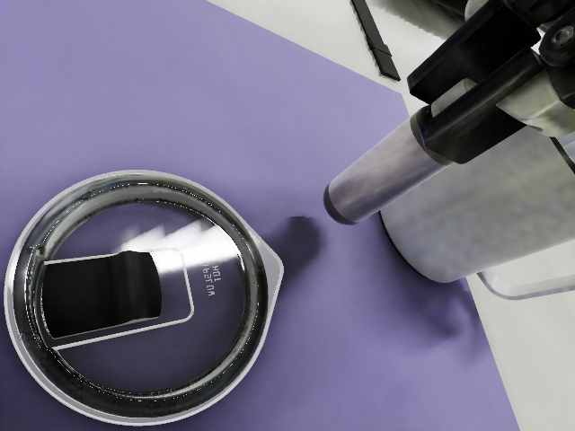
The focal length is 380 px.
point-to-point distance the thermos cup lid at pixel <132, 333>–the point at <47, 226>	1.7 in
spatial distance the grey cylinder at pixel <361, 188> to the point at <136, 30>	5.4 in
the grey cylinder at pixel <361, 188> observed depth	6.2 in
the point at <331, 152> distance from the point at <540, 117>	5.7 in
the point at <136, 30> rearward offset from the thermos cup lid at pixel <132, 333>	2.5 in
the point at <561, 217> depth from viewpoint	6.7 in
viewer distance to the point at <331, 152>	9.2 in
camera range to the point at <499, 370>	9.5 in
